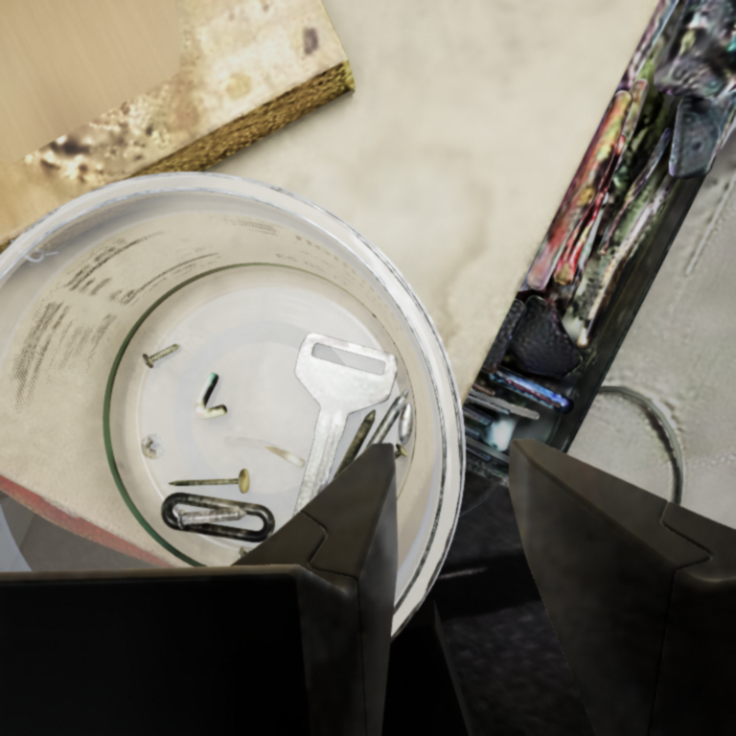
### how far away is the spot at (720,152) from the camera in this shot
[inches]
41.0 in

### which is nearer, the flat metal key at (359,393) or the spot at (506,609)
the flat metal key at (359,393)

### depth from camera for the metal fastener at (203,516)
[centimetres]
18.0 cm

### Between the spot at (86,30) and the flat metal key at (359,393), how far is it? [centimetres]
13.4 cm

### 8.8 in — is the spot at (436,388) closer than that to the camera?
yes

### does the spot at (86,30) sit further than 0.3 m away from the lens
no

